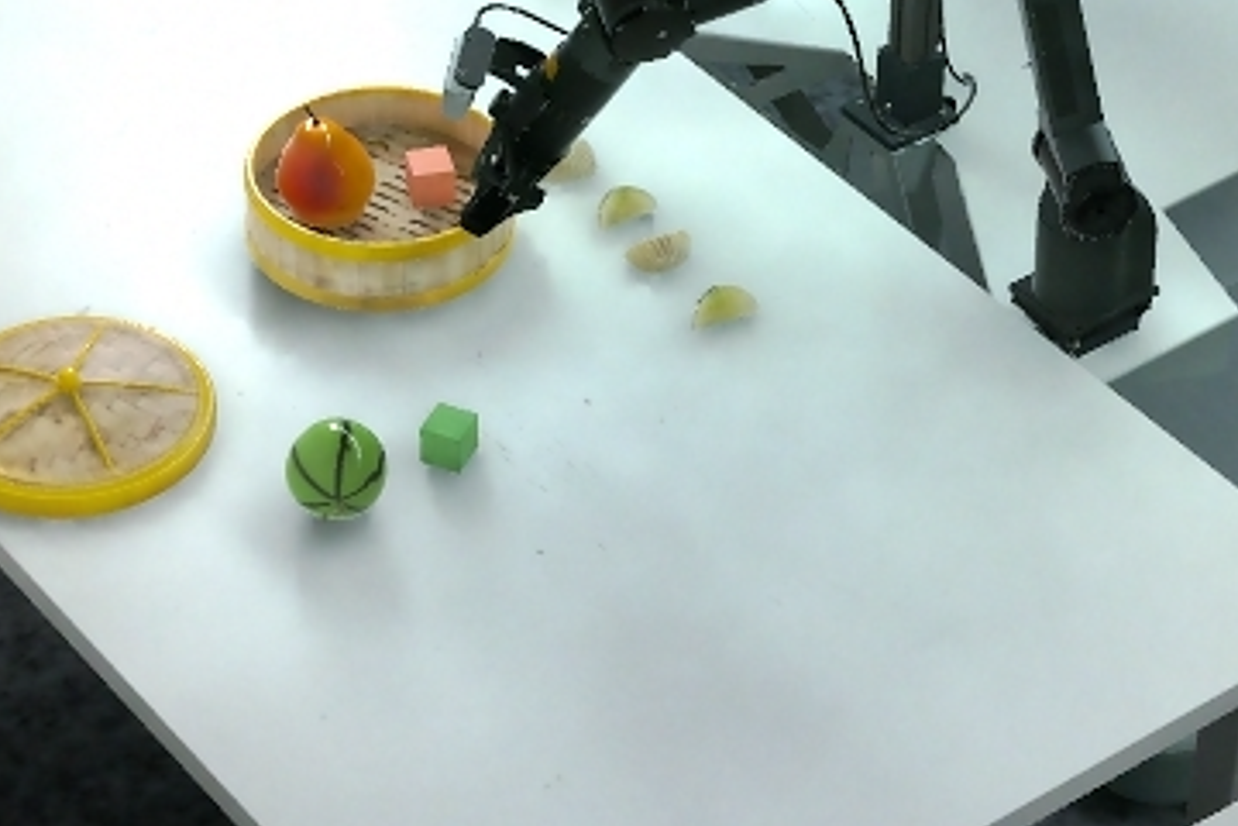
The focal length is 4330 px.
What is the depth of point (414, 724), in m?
3.072
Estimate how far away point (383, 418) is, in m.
3.342
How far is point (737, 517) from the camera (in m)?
3.260
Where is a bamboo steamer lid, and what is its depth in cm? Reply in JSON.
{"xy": [39, 425], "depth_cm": 327.8}
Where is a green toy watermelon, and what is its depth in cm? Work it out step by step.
Pixel: (328, 469)
Endpoints: (301, 433), (372, 505)
Size in pixels = sqrt((372 - 301)**2 + (505 - 433)**2) = 101 px
Physical size ~ 7.5 cm
Distance = focal length * physical size / size in pixels = 4330 * 7.5 / 101 = 321.5 cm
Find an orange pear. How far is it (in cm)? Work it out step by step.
Pixel: (342, 170)
Endpoints: (281, 153), (371, 197)
Size in pixels = sqrt((371 - 281)**2 + (197 - 153)**2) = 100 px
Physical size ~ 8.0 cm
Distance = focal length * physical size / size in pixels = 4330 * 8.0 / 100 = 346.4 cm
